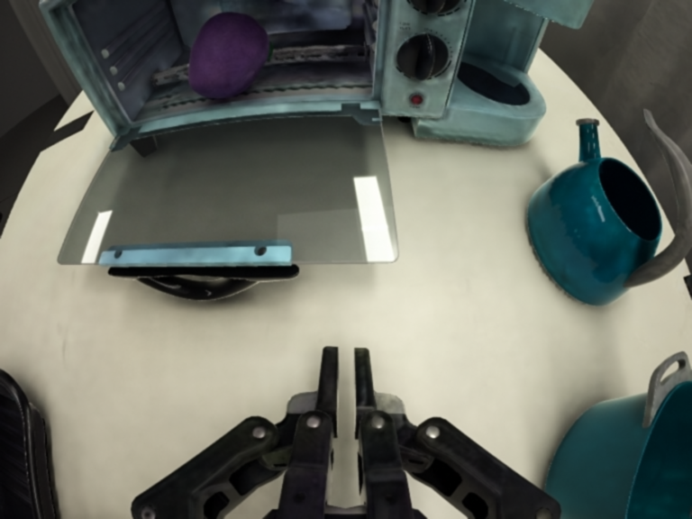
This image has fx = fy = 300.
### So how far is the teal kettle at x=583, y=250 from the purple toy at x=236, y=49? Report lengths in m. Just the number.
0.296

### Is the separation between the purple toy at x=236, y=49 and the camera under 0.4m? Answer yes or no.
Yes.

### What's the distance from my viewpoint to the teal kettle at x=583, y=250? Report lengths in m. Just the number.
0.164

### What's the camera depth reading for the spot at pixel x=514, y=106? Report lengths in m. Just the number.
0.226

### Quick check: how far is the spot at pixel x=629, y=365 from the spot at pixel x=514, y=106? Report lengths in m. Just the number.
0.254

